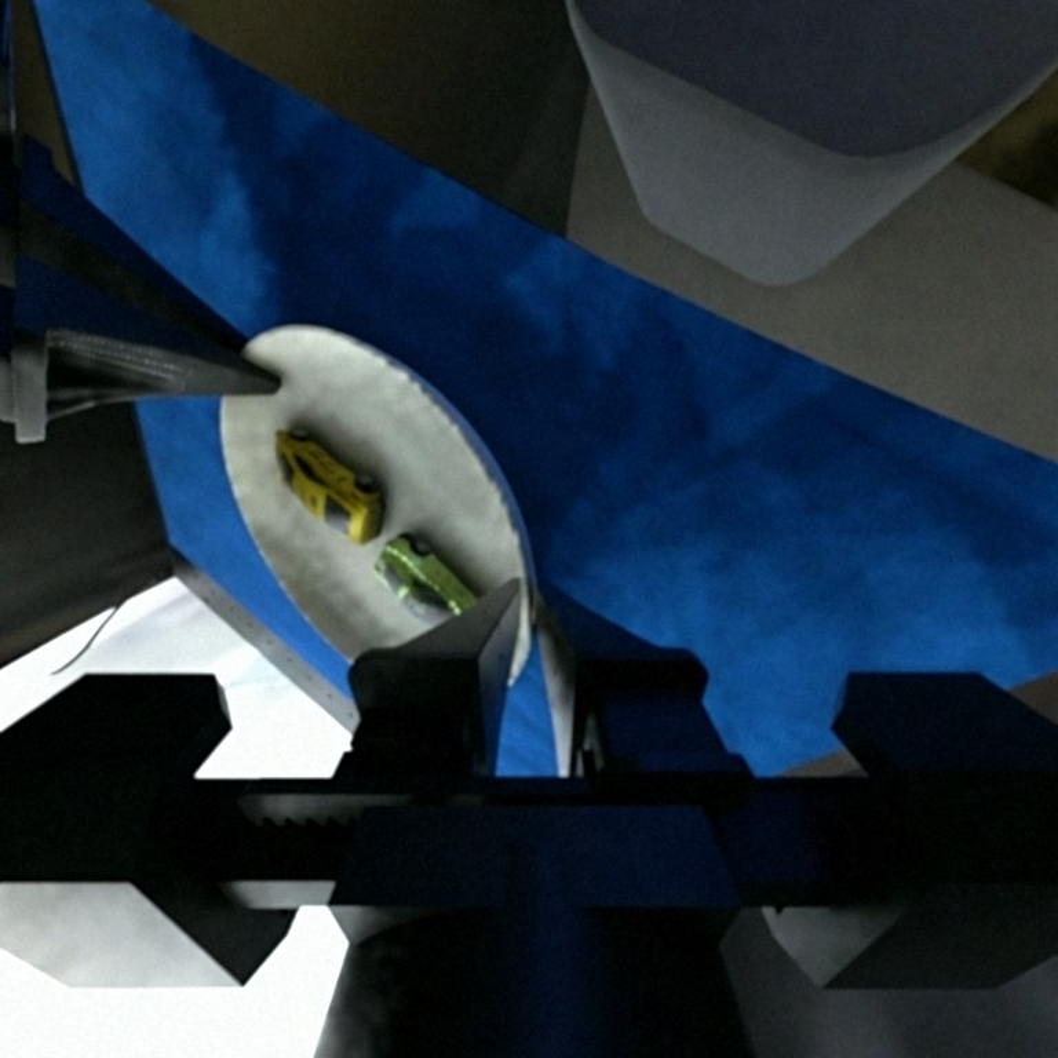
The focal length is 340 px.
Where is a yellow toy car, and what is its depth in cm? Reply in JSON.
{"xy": [345, 502], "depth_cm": 16.3}
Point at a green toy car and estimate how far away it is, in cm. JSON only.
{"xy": [419, 588], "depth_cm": 16.2}
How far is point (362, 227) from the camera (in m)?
0.134
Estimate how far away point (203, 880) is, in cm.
5.6
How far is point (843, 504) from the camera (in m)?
0.103
